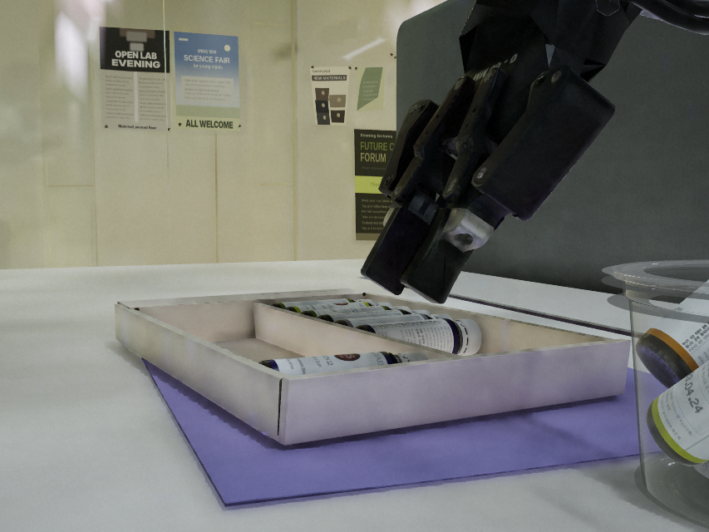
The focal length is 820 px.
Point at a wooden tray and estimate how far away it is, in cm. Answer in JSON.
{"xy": [232, 344], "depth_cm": 54.2}
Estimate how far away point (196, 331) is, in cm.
54.8
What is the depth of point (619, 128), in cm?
88.7
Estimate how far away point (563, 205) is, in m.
0.984
